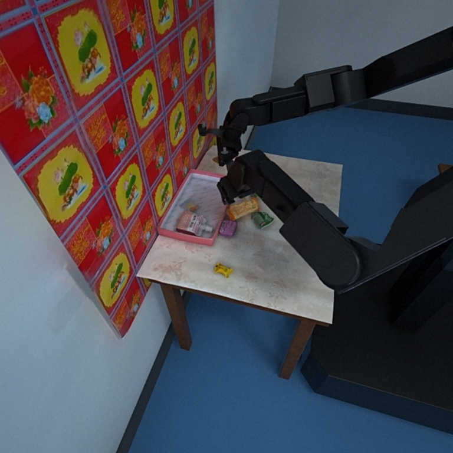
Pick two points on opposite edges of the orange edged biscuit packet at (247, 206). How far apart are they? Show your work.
True size ≈ 10.4 cm
Edges: (228, 214), (258, 203)
Size in pixels = sqrt((258 - 228)^2 + (214 - 203)^2) = 32 px
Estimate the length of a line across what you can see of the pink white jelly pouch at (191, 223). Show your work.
True size ≈ 8.5 cm
Edges: (179, 220), (207, 227)
Size in pixels = sqrt((207 - 179)^2 + (227 - 220)^2) = 29 px
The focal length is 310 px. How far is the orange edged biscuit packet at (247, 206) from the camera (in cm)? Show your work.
Depth = focal length * true size / size in pixels = 310 * 10.4 / 32 = 100.8 cm
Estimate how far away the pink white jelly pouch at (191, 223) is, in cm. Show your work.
Depth = focal length * true size / size in pixels = 310 * 8.5 / 29 = 90.9 cm
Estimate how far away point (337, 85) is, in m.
0.889
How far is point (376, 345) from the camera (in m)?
1.050
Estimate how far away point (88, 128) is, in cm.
54.0
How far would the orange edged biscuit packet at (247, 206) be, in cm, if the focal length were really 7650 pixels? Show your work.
Depth = focal length * true size / size in pixels = 7650 * 10.4 / 32 = 2486.2 cm
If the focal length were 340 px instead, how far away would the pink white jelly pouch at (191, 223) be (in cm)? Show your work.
Depth = focal length * true size / size in pixels = 340 * 8.5 / 29 = 99.7 cm
